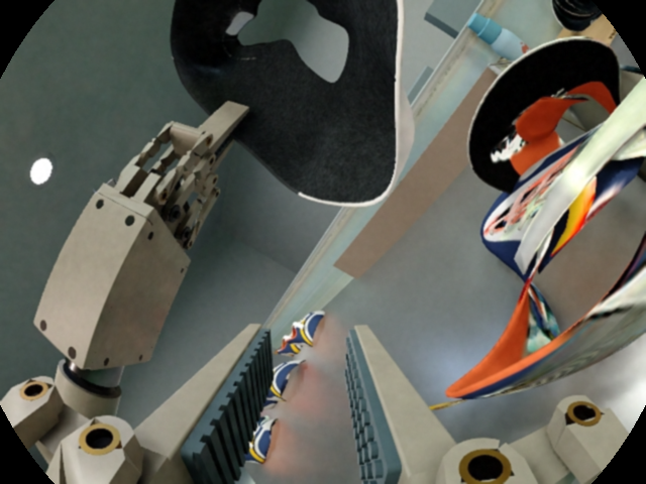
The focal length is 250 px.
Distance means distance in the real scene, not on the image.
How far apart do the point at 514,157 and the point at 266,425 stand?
1007mm

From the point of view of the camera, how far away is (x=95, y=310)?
7.0cm

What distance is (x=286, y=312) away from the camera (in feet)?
4.593

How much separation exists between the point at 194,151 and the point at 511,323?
0.248 m

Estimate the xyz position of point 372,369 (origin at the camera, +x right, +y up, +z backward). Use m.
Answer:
(0.011, -0.027, -0.048)

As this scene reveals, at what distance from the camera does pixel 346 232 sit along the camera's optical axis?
34.39 inches

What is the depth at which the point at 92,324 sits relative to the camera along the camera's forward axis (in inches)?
2.64

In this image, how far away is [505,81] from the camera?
0.130 metres

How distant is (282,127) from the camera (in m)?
0.173

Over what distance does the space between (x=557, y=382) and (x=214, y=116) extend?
369 millimetres

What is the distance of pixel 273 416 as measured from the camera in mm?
877

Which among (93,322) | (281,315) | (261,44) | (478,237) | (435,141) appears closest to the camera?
(93,322)

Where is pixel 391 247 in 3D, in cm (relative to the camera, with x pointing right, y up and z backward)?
(22.1, -1.8, -78.9)

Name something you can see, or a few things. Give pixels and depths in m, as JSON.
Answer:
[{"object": "orange lined shoe", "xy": [497, 167], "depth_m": 0.229}, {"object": "divider panel", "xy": [415, 188], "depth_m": 0.634}]

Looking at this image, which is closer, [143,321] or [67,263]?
[67,263]

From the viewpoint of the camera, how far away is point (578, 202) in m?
0.087

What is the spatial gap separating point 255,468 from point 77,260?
1.030 meters

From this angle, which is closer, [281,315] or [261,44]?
[261,44]
